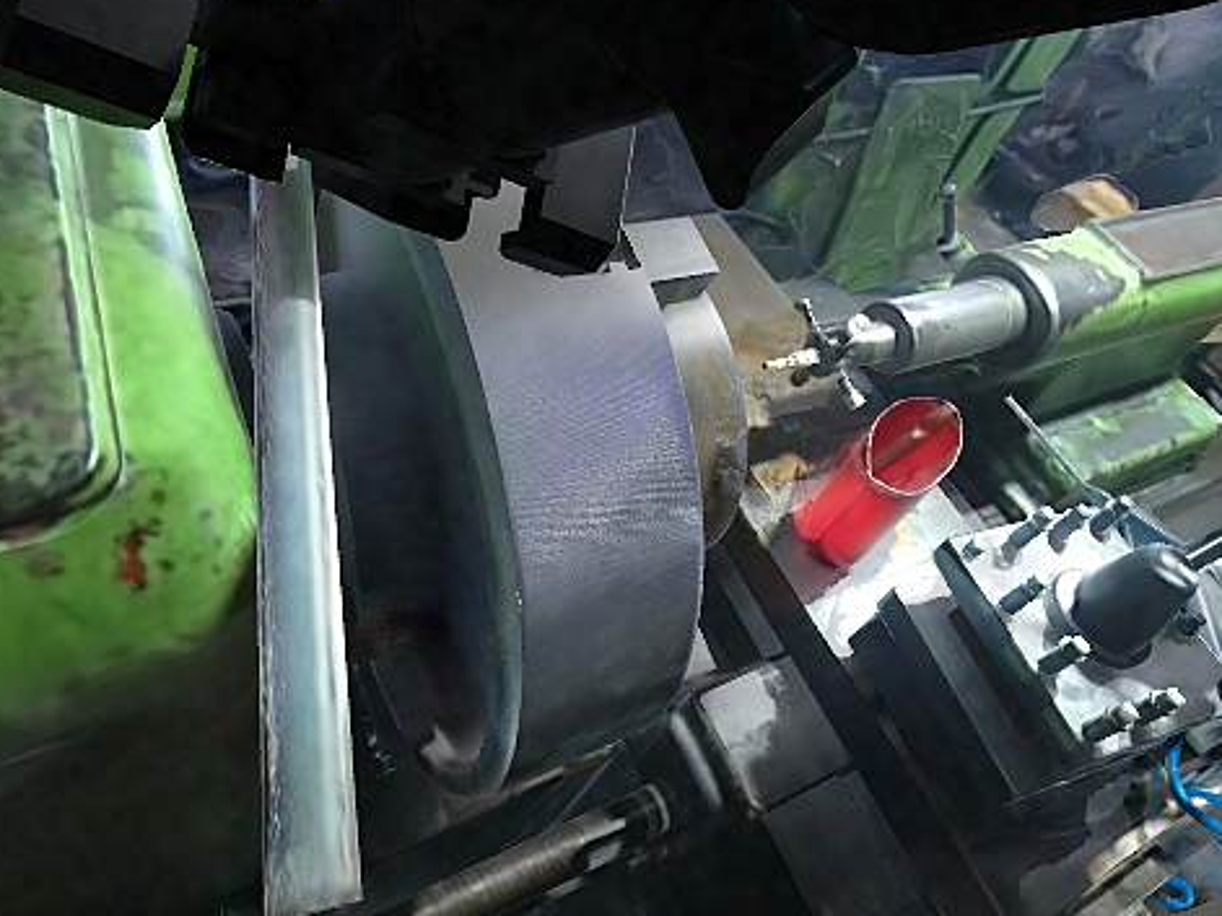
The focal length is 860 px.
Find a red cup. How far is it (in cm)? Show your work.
Pixel: (917, 455)
Edges: (811, 557), (949, 404)
Size in pixels = sqrt((949 - 811)^2 + (557 - 404)^2) = 206 px
Actual size: about 16.4 cm
Distance from the camera = focal length * actual size / size in pixels = 860 * 16.4 / 206 = 68.5 cm
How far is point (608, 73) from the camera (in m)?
0.154
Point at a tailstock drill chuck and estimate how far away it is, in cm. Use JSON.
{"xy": [883, 341], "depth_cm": 70.0}
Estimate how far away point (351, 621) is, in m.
0.452
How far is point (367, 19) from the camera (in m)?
0.193
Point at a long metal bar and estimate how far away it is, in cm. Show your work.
Pixel: (294, 688)
Edges: (257, 539), (337, 535)
Size in pixels = sqrt((337 - 257)^2 + (539 - 535)^2) = 80 px
Actual size: about 2.0 cm
Distance from the camera = focal length * actual size / size in pixels = 860 * 2.0 / 80 = 21.5 cm
